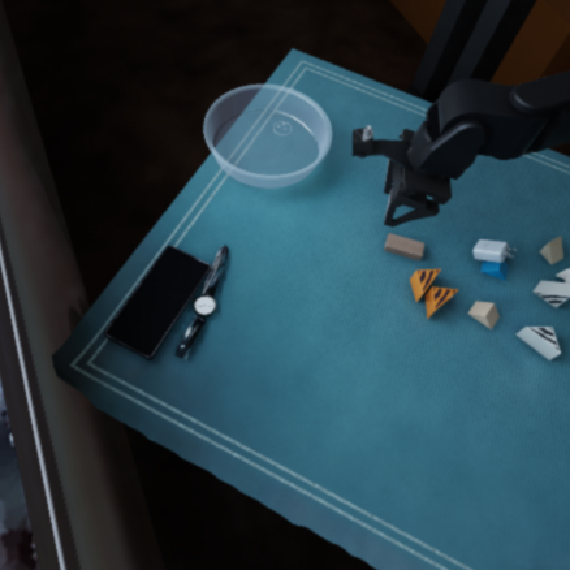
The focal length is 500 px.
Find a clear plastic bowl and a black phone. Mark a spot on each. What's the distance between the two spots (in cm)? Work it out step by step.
Clear plastic bowl: at (285, 122), depth ≈ 93.2 cm
Black phone: at (150, 322), depth ≈ 71.5 cm
Difference in the image plane ≈ 40.7 cm
Depth difference = 93.2 - 71.5 = 21.7 cm
Total distance = √(difference in the image plane² + depth difference²) = √(40.7² + 21.7²) = 46.1 cm
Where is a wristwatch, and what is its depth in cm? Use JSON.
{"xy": [208, 309], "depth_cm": 73.2}
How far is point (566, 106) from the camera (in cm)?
55.3
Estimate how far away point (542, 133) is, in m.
0.585
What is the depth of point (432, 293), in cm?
74.6
